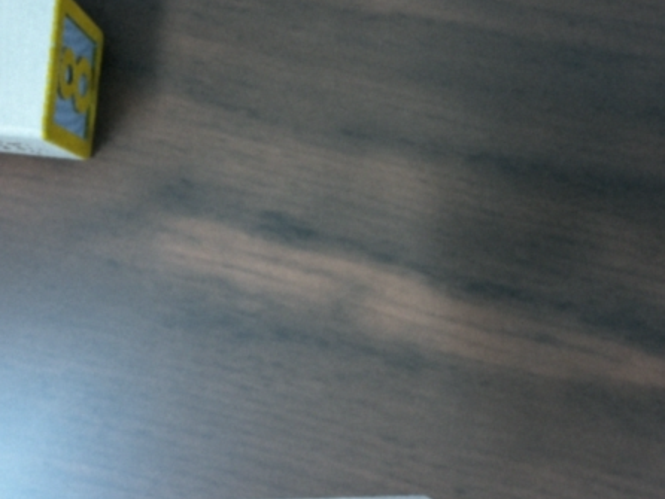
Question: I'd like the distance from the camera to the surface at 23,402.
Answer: In camera coordinates, the surface at 23,402 has a depth of 18.1 cm.

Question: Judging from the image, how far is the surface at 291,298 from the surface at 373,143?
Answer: The estimated distance from the surface at 373,143 to the surface at 291,298 is 4.1 cm.

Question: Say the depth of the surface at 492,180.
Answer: The camera sees the surface at 492,180 at a depth of 18.3 cm.

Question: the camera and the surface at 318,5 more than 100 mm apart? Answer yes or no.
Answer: Yes.

